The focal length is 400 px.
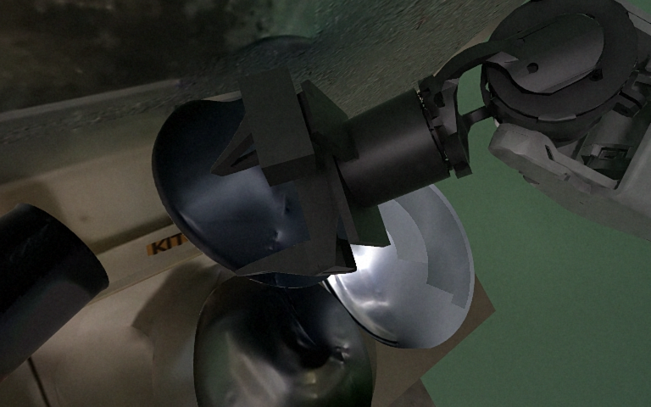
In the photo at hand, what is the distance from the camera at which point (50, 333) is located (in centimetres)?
20.7

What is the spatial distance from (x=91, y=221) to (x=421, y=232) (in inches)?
17.63

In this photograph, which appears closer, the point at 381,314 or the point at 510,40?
the point at 510,40

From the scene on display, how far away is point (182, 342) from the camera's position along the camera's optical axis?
0.43 meters

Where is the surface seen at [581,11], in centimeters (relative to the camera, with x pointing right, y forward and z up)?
(11.9, 18.3, 8.9)

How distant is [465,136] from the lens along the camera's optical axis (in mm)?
255

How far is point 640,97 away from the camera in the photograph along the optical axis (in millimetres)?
172

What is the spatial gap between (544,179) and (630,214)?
0.154 ft

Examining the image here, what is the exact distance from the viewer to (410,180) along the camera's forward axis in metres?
0.22

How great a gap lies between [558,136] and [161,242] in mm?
404

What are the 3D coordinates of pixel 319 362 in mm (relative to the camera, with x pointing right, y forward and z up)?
(-8, 468, -188)

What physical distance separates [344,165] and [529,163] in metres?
0.10

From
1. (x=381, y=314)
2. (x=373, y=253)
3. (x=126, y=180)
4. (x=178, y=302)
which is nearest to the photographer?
(x=178, y=302)

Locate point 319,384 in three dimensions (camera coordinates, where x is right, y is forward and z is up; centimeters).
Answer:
(-0.6, 45.9, -21.0)

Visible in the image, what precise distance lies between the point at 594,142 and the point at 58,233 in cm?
31.5

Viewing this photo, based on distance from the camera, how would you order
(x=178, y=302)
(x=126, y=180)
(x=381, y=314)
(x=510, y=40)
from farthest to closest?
(x=381, y=314) > (x=126, y=180) > (x=178, y=302) > (x=510, y=40)

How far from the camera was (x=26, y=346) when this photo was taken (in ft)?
0.64

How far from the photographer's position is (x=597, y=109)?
0.18m

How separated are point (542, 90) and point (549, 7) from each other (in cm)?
4.3

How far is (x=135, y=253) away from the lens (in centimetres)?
43.8

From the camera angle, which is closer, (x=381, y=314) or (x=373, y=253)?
(x=381, y=314)

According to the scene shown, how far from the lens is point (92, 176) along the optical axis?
44.7 centimetres

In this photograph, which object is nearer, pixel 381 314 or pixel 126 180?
pixel 126 180
